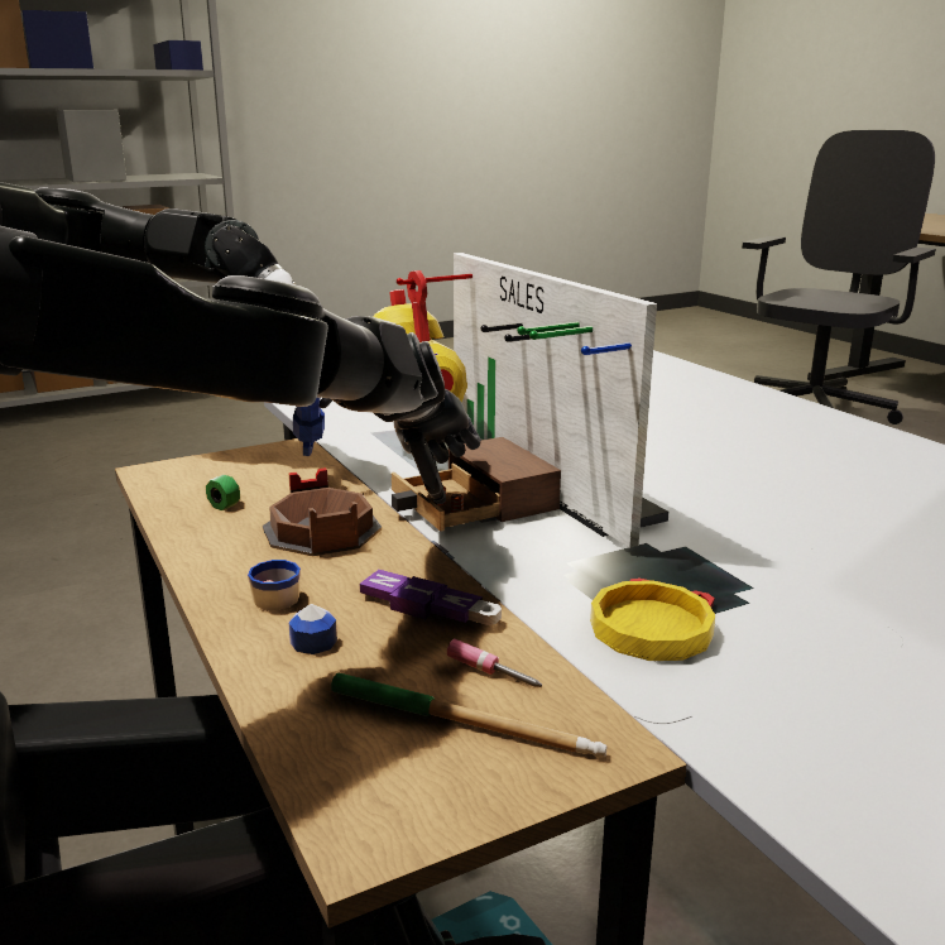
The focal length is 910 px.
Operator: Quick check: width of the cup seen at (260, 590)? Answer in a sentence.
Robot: I'd estimate 4.5 cm.
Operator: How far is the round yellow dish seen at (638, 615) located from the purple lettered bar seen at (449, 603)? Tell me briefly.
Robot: ~17.3 cm
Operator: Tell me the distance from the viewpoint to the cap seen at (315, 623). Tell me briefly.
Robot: Looks like 78.0 cm.
